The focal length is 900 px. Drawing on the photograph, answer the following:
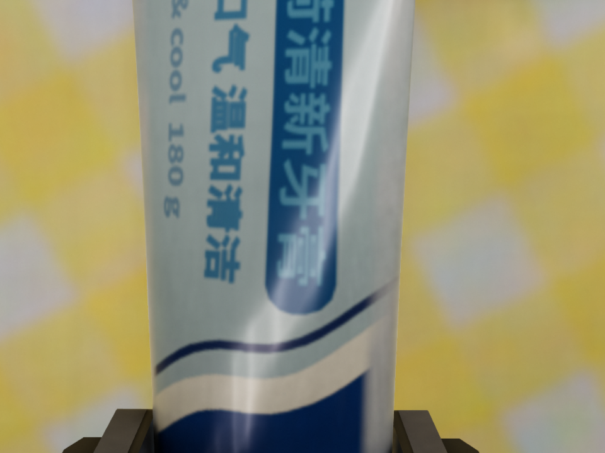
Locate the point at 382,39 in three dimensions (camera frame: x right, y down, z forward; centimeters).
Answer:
(1.2, -2.7, 12.9)

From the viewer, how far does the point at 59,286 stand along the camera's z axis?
233 mm

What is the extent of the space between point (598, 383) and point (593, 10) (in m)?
0.097

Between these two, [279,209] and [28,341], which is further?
[28,341]

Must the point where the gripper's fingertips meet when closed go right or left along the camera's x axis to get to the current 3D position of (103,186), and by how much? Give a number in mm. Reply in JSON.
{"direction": "left", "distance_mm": 46}

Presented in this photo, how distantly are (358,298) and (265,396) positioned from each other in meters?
0.020

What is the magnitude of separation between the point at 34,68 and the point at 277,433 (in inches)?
5.21

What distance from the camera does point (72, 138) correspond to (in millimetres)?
227

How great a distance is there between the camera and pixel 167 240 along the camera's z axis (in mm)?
138

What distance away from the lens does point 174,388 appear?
0.449ft

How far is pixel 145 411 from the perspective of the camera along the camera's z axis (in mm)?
148

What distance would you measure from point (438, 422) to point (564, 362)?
0.121 feet

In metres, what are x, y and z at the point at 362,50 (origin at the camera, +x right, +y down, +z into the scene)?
(0.009, -0.025, 0.129)

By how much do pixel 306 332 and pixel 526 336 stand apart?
124mm

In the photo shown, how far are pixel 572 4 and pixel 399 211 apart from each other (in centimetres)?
11.8

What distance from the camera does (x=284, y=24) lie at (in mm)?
131

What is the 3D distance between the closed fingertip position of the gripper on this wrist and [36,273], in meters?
0.109

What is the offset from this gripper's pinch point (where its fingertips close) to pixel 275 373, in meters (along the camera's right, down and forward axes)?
(0.001, -0.020, -0.020)

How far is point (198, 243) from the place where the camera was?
0.134 m

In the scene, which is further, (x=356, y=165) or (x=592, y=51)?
(x=592, y=51)

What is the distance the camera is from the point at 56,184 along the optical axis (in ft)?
0.750

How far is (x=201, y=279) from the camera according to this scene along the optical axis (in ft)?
0.438

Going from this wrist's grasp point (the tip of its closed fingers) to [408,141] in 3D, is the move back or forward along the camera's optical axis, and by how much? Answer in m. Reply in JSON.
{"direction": "forward", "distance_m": 0.079}

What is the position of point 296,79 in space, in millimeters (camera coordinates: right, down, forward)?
(-1, -21, 130)
